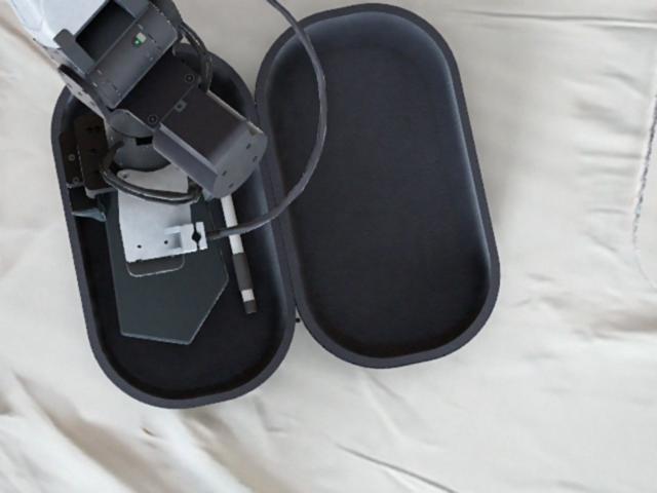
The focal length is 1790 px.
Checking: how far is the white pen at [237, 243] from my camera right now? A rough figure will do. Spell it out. One hundred forty-eight centimetres
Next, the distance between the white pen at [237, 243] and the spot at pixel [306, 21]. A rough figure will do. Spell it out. Nineteen centimetres
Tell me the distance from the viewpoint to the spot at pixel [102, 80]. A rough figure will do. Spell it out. One hundred eighteen centimetres
